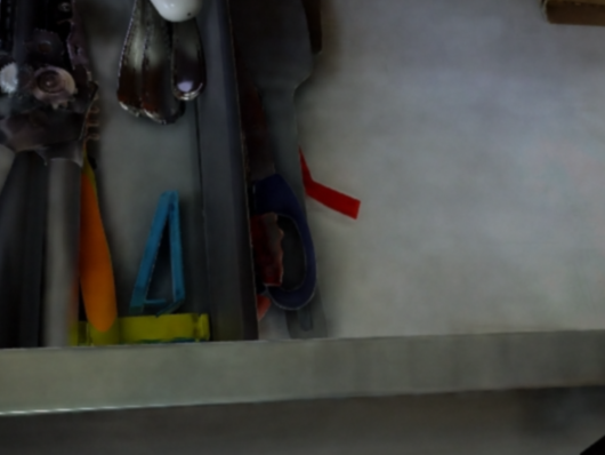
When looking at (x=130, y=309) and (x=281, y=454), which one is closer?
(x=281, y=454)

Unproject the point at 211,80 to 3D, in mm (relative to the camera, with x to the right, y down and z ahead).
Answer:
(-53, -85, 442)

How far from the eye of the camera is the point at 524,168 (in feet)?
1.64

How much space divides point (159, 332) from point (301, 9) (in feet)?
0.80

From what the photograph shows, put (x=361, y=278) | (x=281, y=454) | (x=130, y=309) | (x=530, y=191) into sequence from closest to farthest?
(x=281, y=454)
(x=130, y=309)
(x=361, y=278)
(x=530, y=191)

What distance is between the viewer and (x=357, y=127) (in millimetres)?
489

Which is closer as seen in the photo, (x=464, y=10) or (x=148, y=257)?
(x=148, y=257)

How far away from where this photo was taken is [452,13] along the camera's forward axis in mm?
558

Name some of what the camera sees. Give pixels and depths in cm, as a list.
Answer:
- metal can opener (49,105): 40.0 cm
- blue clip (145,271): 38.9 cm
- spoon (132,97): 44.0 cm
- metal utensil (156,62): 45.8 cm

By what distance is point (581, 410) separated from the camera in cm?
28.4

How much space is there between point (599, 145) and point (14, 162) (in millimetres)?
376

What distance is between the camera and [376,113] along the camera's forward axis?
49.8cm

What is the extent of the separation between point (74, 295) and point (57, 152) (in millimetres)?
78

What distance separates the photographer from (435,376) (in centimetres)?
24.3

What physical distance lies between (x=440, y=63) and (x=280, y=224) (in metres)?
0.18

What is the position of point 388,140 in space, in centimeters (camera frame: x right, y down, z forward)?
(5.5, -5.6, 48.9)

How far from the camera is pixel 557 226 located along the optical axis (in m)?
0.48

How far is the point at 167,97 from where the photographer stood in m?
0.45
